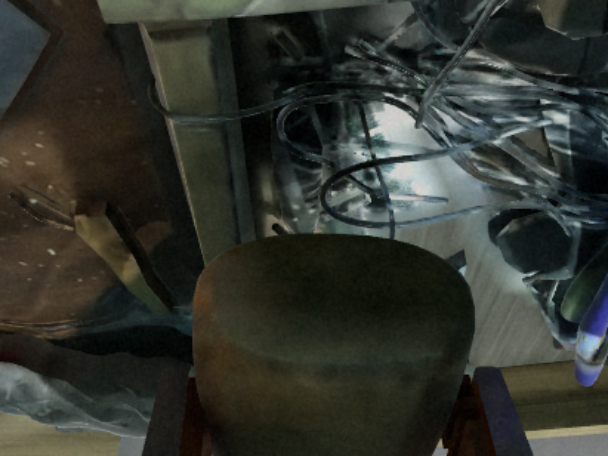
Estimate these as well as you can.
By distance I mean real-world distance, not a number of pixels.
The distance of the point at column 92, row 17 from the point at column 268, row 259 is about 8.4cm.
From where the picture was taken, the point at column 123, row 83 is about 16.4cm away.
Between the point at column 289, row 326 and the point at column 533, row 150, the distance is 10.9cm.
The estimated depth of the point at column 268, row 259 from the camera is 9.2cm.
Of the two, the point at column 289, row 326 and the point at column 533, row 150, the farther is the point at column 533, row 150.
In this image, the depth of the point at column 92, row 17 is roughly 14.9cm.
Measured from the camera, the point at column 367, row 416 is 9.2cm away.
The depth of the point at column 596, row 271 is 19.6cm.
